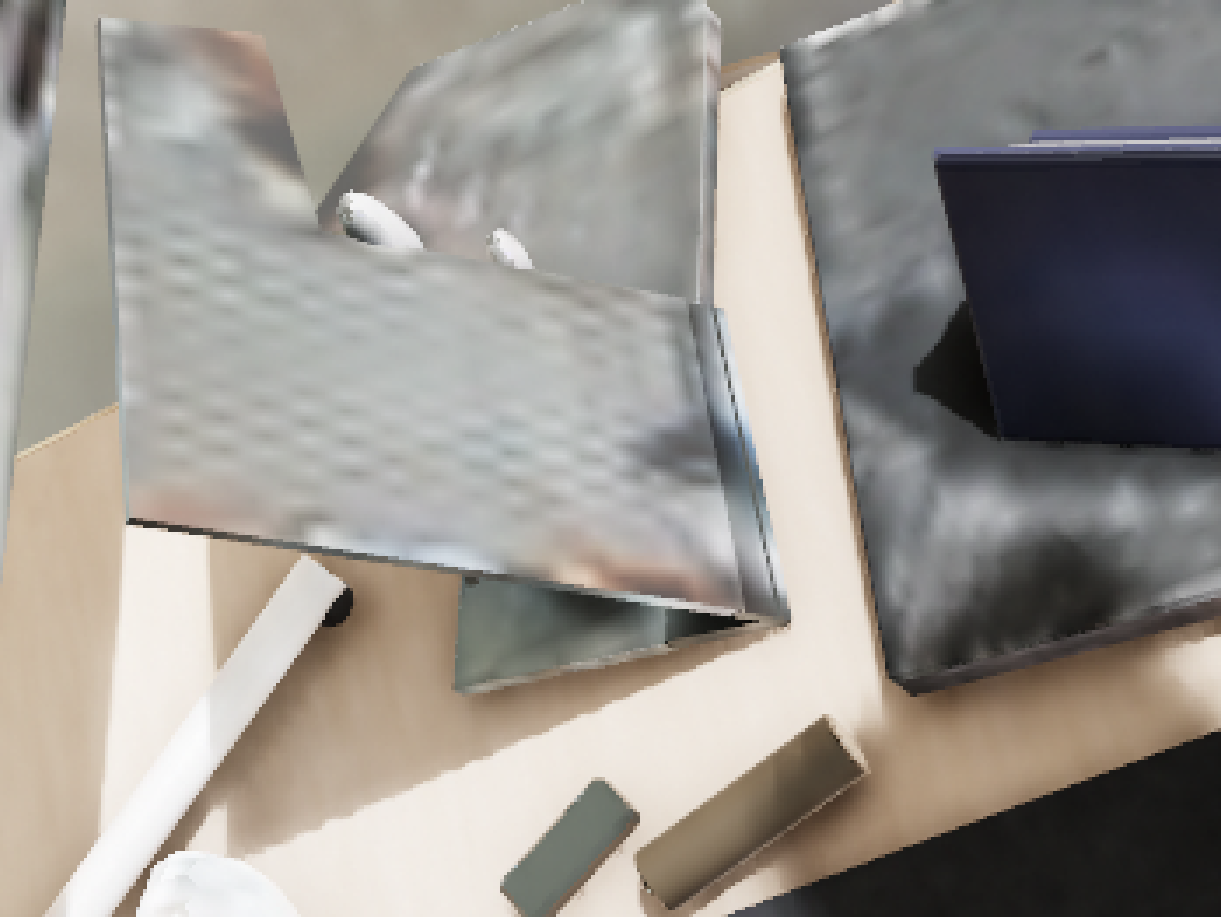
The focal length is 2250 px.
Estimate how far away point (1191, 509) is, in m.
0.410
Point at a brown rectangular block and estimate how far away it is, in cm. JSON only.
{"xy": [694, 838], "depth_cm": 43.9}
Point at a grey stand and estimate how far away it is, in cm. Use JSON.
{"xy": [281, 362], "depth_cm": 42.0}
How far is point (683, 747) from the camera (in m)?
0.461
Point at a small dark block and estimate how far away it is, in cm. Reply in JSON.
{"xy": [561, 859], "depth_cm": 46.0}
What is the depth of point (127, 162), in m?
0.422
